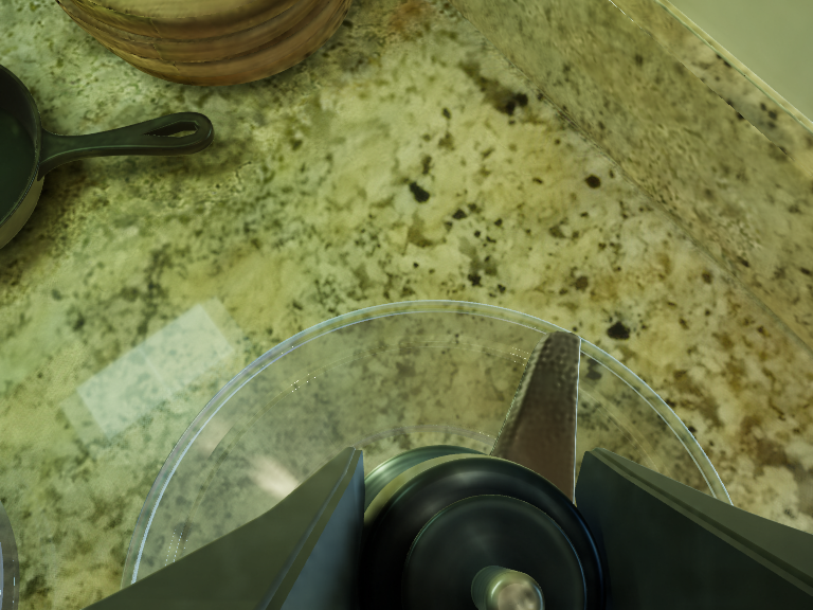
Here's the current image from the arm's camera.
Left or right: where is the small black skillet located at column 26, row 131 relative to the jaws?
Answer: Should be left.
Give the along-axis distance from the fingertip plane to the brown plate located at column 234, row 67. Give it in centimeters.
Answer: Roughly 36.0 centimeters.
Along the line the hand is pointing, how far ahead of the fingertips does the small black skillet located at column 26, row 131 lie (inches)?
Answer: 13.6 inches.
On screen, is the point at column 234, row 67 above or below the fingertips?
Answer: The point at column 234, row 67 appears above the fingertips in the picture.
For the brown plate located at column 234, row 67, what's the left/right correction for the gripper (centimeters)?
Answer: From here, 11.5 centimeters to the left.
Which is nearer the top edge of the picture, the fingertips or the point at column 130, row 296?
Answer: The point at column 130, row 296 is closer to the top edge than the fingertips.
